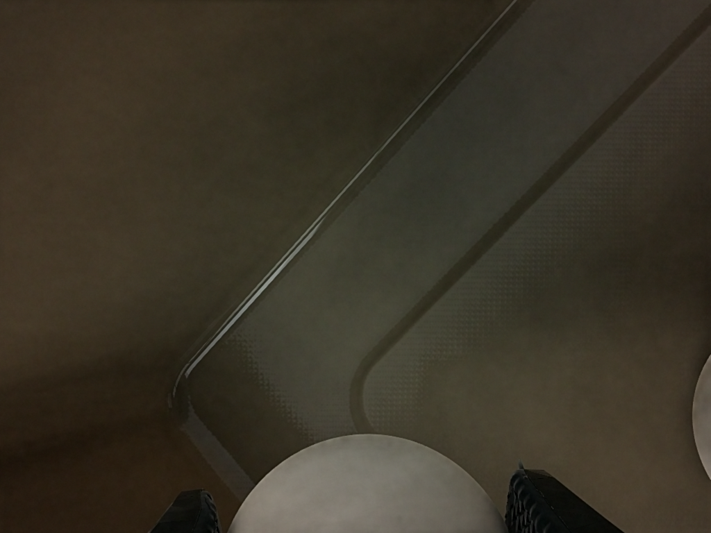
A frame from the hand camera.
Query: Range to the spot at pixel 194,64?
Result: about 13 centimeters
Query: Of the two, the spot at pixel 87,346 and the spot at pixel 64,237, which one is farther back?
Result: the spot at pixel 87,346
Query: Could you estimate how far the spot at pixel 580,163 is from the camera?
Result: about 16 centimeters
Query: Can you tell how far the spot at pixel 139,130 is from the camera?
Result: about 13 centimeters
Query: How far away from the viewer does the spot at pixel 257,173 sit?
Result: about 16 centimeters
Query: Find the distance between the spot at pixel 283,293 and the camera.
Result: about 18 centimeters
